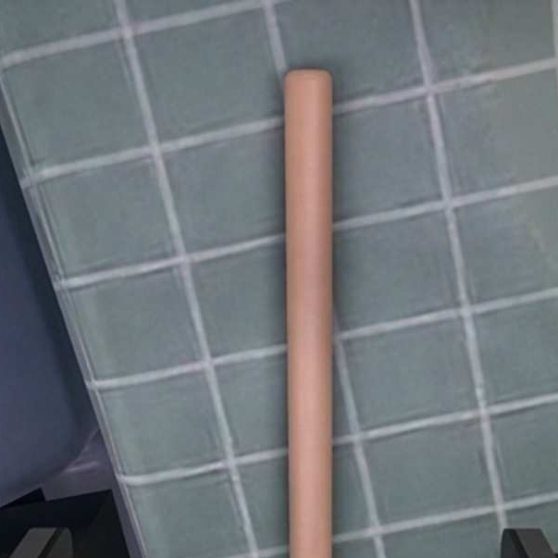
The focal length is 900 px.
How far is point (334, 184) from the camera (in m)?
0.314
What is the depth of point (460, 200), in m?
0.316
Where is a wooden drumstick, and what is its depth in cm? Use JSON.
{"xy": [299, 88], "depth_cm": 29.1}
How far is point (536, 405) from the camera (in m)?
0.334
